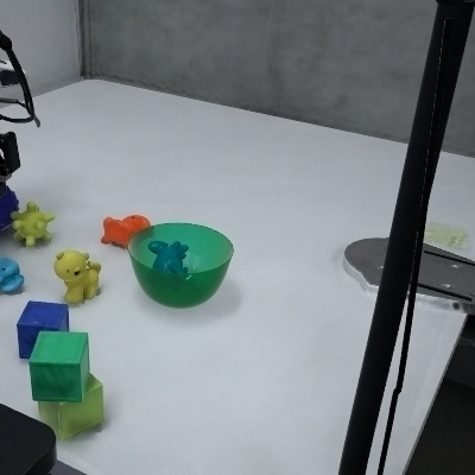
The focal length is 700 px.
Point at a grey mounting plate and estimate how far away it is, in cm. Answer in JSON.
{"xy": [441, 272], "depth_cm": 110.1}
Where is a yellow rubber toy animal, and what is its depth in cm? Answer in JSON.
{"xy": [82, 286], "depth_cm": 101.0}
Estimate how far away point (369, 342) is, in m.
0.569
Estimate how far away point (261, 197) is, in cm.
136.8
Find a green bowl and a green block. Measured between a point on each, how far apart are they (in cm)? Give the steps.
Green bowl: at (192, 285), depth ≈ 95.5 cm
Green block: at (49, 375), depth ≈ 73.4 cm
Offset in the image plane ≈ 16.8 cm
Depth offset = 95.5 − 73.4 = 22.1 cm
Total distance = √(offset in the image plane² + depth offset²) = √(16.8² + 22.1²) = 27.8 cm
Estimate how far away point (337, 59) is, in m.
1.681
